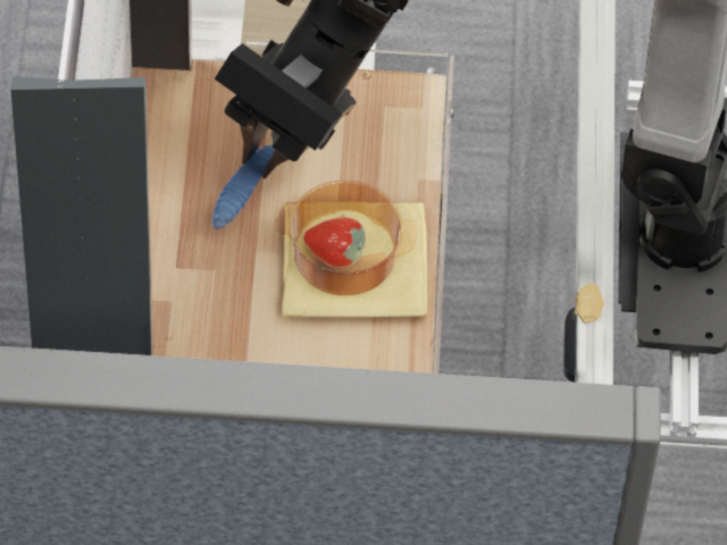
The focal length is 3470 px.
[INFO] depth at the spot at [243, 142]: 2.65 meters.
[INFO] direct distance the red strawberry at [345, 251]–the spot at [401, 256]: 0.06 meters.
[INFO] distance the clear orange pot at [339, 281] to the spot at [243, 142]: 0.13 meters.
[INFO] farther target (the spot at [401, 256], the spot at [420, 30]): The spot at [420, 30].
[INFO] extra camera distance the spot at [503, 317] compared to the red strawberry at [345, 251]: 0.74 meters.
